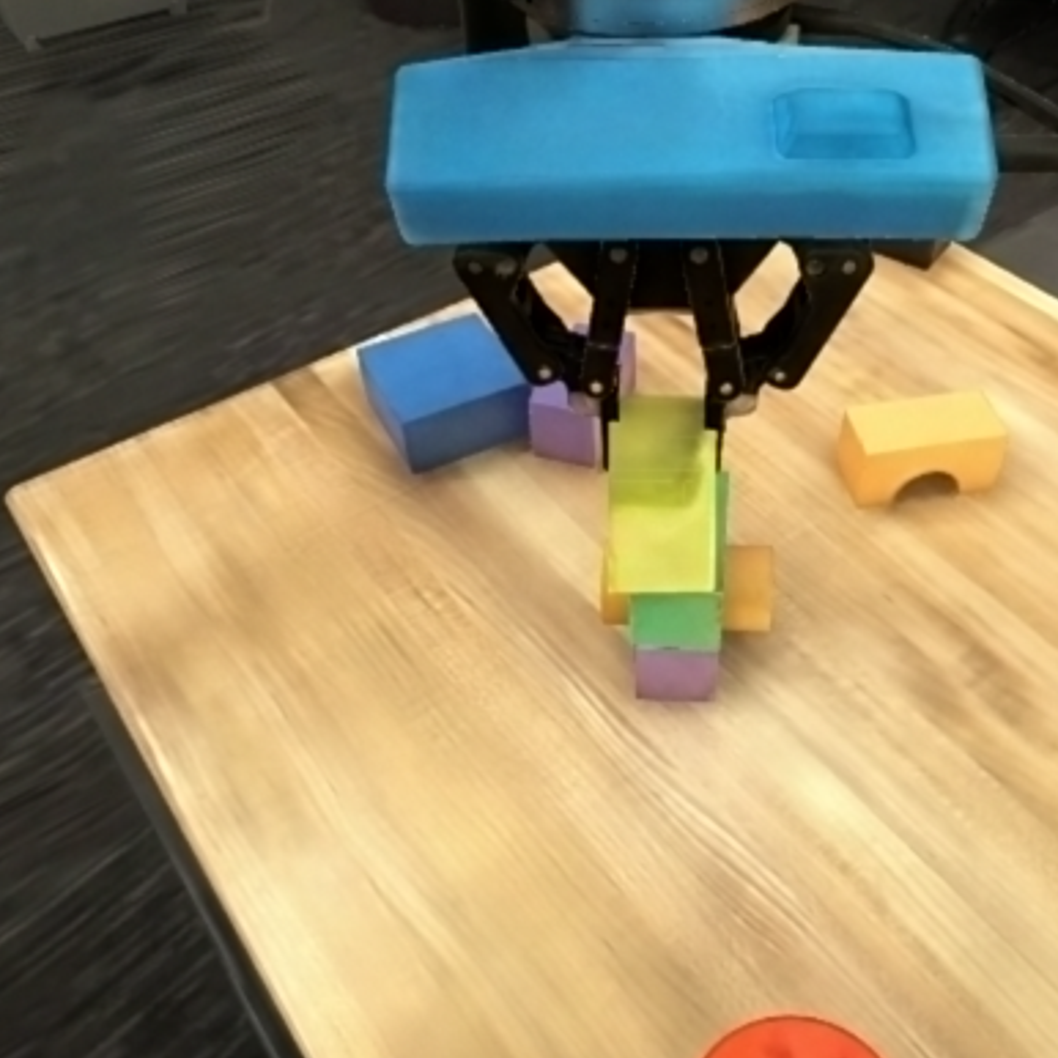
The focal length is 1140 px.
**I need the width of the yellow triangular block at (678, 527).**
39 mm.

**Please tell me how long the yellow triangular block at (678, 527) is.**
72 mm.

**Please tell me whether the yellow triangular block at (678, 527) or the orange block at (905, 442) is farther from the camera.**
The orange block.

